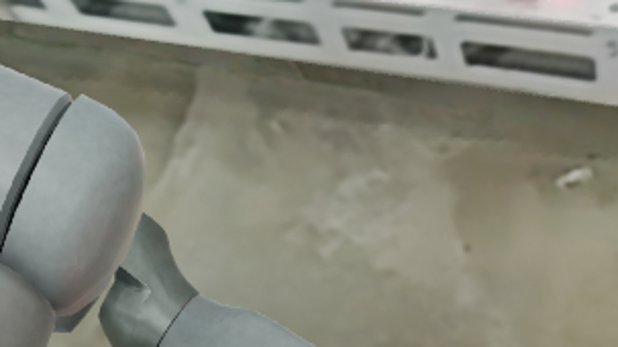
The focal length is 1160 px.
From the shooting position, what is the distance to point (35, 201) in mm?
494

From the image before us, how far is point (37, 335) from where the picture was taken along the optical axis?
50.8 cm

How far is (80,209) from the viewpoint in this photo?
1.637 ft

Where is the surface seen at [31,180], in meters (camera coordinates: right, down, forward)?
(-0.118, 0.003, 0.493)

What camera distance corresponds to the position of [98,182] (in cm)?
50.5

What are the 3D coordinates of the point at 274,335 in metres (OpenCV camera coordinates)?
(-0.025, 0.115, 0.825)

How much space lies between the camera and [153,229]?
86.5 centimetres

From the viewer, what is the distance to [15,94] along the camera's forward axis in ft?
1.688

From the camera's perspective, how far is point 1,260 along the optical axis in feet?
1.640

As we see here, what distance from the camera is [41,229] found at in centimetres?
49.5

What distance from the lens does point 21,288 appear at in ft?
1.626

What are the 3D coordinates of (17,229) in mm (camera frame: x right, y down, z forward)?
(-125, 24, 494)
